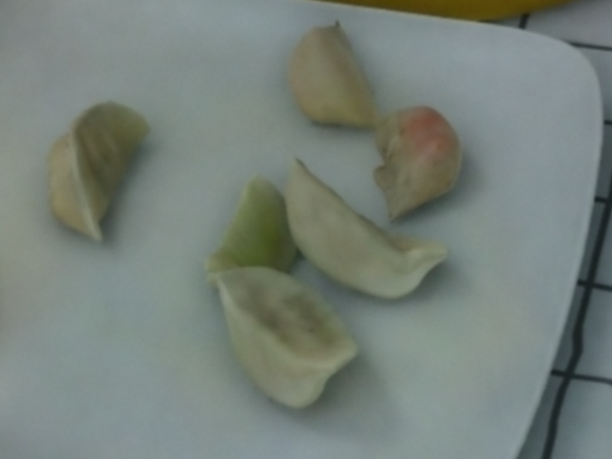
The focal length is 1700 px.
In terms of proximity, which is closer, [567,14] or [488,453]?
[488,453]

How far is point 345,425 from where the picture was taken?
0.508 meters

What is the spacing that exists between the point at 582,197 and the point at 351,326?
8.8 centimetres

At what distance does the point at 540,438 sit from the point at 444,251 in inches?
2.62

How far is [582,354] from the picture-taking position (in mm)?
533

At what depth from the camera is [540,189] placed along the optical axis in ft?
1.875

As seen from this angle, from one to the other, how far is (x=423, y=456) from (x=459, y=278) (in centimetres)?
7.5

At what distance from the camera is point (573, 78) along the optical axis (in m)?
0.589

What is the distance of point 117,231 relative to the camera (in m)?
0.563

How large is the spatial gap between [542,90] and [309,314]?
0.133 metres

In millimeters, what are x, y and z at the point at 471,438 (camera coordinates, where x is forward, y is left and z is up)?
(497, -48, -61)

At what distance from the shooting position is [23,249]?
559 mm

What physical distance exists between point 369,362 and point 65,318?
0.321ft

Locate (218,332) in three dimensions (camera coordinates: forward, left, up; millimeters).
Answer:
(534, 28, -32)

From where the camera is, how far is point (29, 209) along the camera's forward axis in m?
0.573

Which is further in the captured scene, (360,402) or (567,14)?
(567,14)

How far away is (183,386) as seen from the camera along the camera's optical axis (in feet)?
1.701

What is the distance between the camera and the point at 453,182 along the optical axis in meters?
0.570

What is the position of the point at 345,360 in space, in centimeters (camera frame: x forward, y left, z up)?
(48.7, -1.1, -3.8)

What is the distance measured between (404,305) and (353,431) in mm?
53
